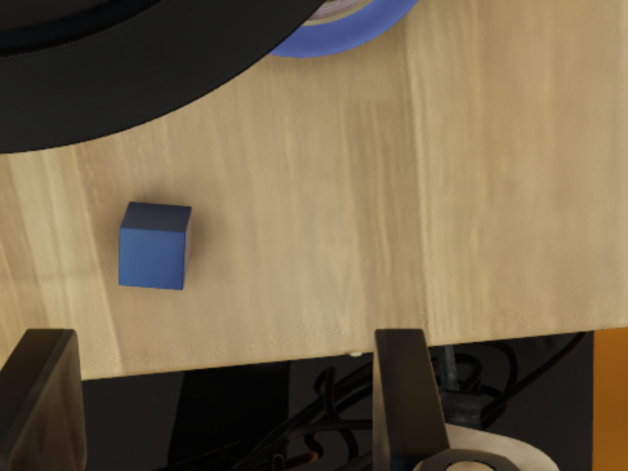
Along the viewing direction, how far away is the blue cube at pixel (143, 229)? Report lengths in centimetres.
40.9 cm from the camera.

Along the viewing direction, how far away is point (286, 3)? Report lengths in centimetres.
12.5 cm from the camera.

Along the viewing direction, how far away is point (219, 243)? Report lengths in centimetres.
44.0 cm from the camera.

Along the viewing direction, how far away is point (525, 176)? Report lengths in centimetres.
42.8 cm from the camera.

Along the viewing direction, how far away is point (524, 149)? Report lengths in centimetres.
42.3 cm from the camera.

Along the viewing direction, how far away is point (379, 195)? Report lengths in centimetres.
43.2 cm from the camera.

